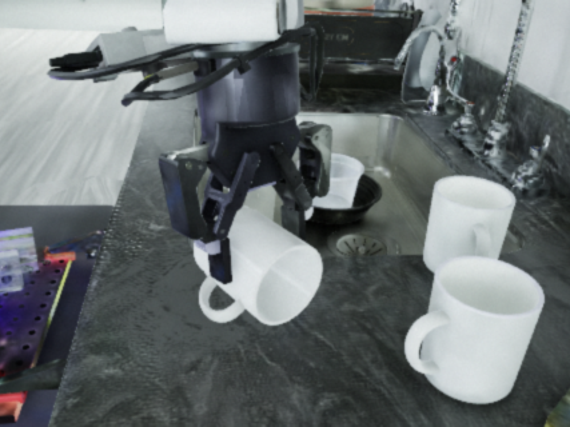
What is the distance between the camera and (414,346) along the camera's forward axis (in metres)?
0.404

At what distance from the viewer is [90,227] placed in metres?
0.877

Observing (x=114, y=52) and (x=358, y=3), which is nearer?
(x=114, y=52)

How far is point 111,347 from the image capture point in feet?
1.536

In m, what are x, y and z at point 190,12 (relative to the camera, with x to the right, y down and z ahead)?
(-0.052, -0.109, 0.310)

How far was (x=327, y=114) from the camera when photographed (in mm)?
1087

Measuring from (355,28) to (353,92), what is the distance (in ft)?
0.436

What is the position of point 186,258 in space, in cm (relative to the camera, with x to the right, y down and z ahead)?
(-10.3, 4.7, 59.2)

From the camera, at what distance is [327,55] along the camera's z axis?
111.5 centimetres

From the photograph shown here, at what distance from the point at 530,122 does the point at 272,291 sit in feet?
1.914

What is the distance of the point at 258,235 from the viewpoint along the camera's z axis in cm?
43.2

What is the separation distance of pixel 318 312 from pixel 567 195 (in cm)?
45.1

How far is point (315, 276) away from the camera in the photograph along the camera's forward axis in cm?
45.5

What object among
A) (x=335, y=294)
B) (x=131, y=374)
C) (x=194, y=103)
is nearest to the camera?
(x=131, y=374)

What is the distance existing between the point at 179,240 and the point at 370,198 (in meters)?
0.497

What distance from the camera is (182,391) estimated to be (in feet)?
1.410

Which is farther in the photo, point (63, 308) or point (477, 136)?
point (477, 136)
